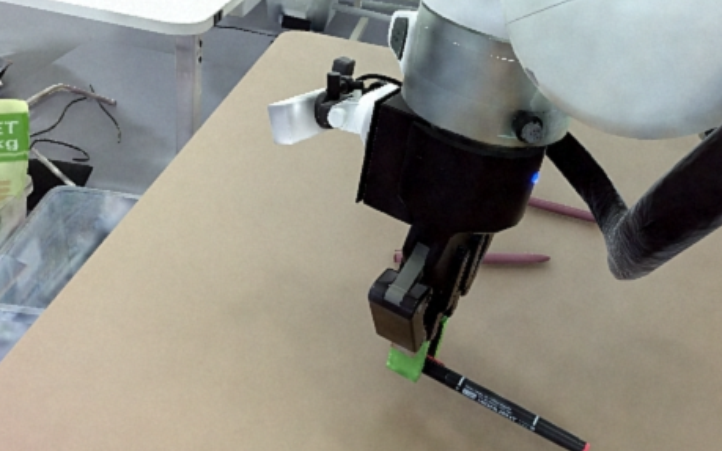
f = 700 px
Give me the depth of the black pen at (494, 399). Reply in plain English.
43.0 centimeters, roughly.
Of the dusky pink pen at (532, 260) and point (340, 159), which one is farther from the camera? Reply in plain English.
Point (340, 159) lies farther out.
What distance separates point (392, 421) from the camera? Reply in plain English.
Point (392, 421) sits about 44.5 centimeters away.
